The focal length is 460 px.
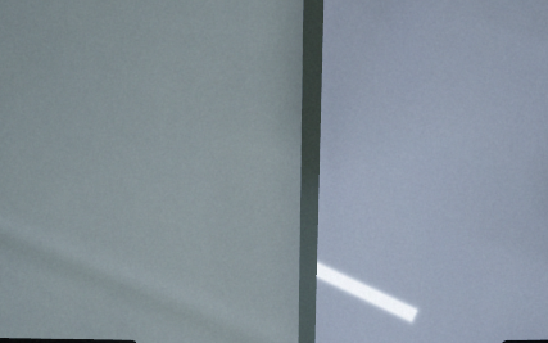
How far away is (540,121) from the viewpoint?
0.10 m

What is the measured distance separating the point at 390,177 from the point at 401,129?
13mm

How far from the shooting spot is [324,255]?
5.05 inches

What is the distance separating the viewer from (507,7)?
0.10 metres

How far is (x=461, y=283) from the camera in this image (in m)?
0.12

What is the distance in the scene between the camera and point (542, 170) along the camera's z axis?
10.4cm

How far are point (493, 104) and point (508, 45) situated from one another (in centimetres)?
1.3

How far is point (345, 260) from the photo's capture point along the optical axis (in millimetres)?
126

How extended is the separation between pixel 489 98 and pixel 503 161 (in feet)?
0.05

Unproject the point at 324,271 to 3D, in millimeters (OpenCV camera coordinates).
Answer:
(14, 29, 129)

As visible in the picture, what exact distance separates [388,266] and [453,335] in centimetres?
2.6

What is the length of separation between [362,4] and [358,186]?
4.5 cm

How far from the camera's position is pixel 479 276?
11.4 cm

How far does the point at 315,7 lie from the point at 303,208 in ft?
0.07

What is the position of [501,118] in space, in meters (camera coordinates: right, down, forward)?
(0.053, -0.012, 0.105)

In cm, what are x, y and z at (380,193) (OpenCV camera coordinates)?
(2.8, 0.6, 11.9)

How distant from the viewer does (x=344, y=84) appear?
0.12 metres

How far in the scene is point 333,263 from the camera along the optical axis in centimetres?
12.8
